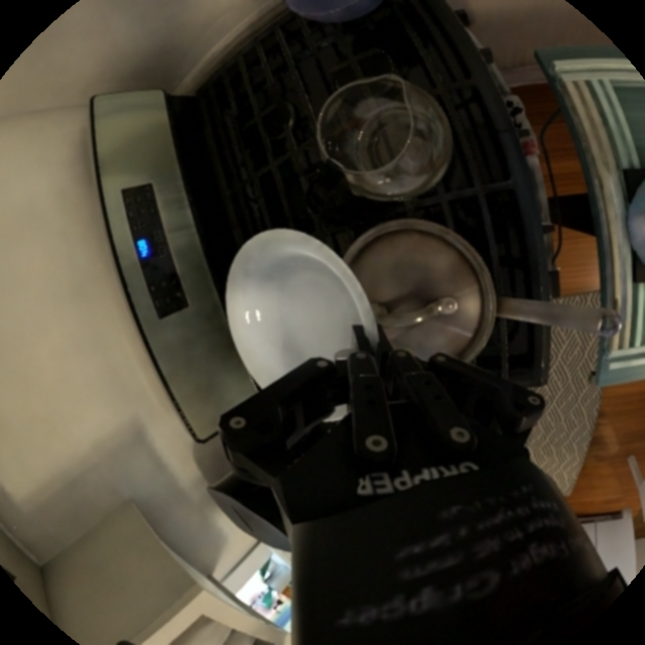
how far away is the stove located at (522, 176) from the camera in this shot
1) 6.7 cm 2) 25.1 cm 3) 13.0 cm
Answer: 2)
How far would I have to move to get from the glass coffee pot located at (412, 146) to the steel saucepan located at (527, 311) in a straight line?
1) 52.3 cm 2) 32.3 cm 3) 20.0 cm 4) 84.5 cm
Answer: 3)
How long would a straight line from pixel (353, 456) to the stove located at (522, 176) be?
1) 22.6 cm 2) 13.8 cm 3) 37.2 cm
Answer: 3)
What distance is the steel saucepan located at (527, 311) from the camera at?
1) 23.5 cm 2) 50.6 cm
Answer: 1)
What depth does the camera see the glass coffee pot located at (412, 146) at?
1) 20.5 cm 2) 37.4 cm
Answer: 1)
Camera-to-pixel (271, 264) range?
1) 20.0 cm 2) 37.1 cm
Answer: 1)
